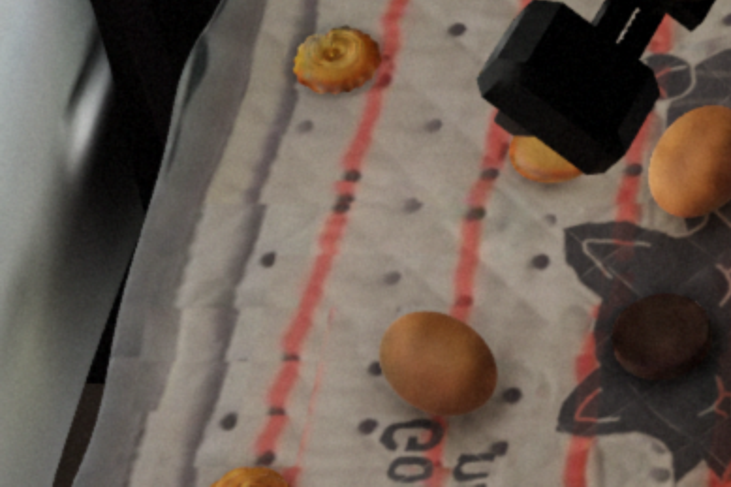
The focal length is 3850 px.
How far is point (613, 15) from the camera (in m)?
1.487
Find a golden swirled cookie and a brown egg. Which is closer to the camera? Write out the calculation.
Golden swirled cookie: pixel (352, 59), depth ≈ 189.5 cm
Brown egg: pixel (431, 377), depth ≈ 170.7 cm
Comparison: 170.7 < 189.5
Closer: brown egg
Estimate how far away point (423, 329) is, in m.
1.716
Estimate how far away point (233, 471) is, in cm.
172.1
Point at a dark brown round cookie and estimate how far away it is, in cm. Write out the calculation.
Pixel: (666, 318)
Endpoints: (611, 336), (712, 336)
Size in the image = 712 - 611 = 101 px
Actual size ≈ 4.6 cm
Depth = focal length × actual size / size in the image = 3850 × 4.6 / 101 = 175.3 cm
